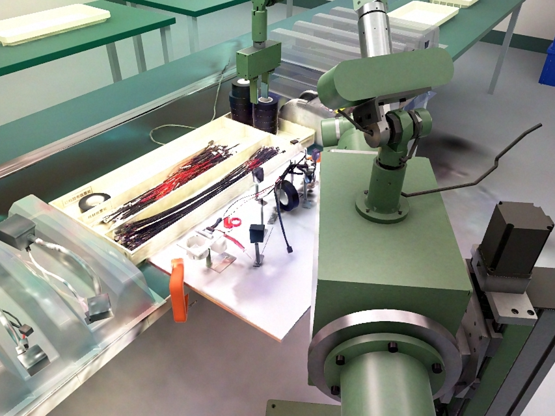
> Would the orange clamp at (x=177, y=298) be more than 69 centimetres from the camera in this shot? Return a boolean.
True
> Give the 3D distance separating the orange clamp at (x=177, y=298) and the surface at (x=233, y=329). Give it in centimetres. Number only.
97
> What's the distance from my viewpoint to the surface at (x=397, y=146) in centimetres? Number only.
51
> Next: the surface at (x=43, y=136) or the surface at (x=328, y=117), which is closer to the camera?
surface at (x=328, y=117)
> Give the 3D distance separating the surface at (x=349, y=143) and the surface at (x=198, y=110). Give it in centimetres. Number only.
95
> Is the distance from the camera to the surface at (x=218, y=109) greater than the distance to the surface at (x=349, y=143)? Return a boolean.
True
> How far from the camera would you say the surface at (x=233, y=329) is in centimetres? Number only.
185
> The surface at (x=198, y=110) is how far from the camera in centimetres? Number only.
164
